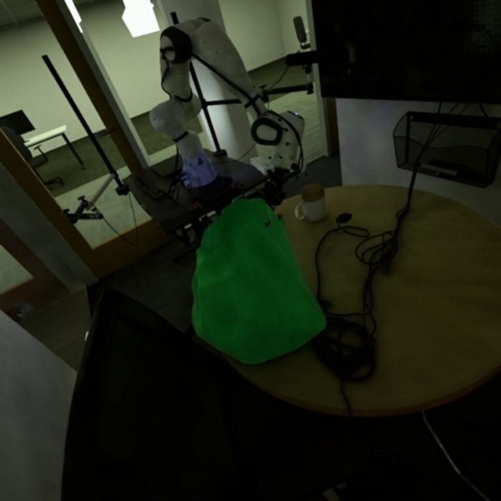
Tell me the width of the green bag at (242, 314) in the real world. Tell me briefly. The real-world width of the green bag at (242, 314) is close to 263 mm.
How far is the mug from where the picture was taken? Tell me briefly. The estimated depth of the mug from the camera is 1043 mm.
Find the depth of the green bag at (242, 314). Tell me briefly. The green bag at (242, 314) has a depth from the camera of 565 mm.
